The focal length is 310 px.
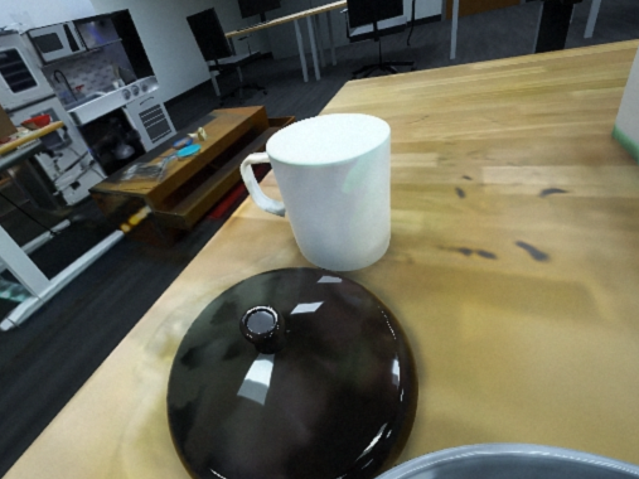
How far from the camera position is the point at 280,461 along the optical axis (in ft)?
0.419

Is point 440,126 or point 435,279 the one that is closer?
point 435,279

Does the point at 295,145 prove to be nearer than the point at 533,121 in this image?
Yes

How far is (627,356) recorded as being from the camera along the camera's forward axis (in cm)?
16.2

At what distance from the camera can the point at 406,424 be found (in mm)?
142

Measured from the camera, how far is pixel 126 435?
14.8 cm

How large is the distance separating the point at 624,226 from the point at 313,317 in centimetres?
18.5

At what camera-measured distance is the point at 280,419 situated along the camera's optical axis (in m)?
0.136

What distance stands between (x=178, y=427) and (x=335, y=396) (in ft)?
0.231

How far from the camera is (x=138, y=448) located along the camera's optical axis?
5.66 inches

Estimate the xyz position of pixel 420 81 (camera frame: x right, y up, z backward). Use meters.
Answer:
(0.147, 0.251, -0.497)

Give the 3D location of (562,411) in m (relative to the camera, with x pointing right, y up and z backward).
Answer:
(0.086, -0.061, -0.148)

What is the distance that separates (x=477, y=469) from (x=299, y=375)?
0.248 ft

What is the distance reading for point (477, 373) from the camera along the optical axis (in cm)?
16.0

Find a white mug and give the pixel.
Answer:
(330, 177)

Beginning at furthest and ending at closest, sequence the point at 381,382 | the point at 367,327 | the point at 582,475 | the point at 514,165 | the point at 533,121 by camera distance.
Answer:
the point at 533,121
the point at 514,165
the point at 367,327
the point at 381,382
the point at 582,475

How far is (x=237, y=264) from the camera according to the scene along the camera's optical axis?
23.1 centimetres

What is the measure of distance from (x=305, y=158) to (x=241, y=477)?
0.456ft
